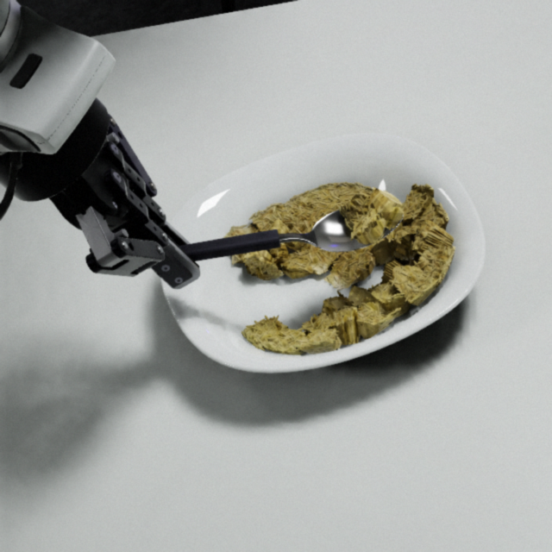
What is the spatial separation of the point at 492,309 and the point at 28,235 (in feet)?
1.196

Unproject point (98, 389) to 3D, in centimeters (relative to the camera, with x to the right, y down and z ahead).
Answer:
(-11.8, 7.6, 99.0)

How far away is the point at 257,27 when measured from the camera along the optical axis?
124.9 cm

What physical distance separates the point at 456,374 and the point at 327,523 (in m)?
0.133

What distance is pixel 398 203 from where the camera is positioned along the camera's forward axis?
937mm

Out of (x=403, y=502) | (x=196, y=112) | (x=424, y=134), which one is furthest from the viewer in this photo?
(x=196, y=112)

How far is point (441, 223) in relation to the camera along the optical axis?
98.1 centimetres

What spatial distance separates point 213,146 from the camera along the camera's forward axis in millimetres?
1148

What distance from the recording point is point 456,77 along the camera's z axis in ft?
3.758

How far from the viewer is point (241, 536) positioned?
88.1 cm

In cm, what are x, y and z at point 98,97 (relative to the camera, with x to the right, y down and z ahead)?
(-14.6, -14.7, 122.5)

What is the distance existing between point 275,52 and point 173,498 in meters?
0.448

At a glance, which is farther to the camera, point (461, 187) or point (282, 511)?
point (461, 187)

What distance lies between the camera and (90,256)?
33.74 inches

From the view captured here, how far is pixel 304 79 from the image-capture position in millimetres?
1184

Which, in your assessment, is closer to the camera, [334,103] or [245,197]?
[245,197]

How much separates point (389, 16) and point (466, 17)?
0.212 ft
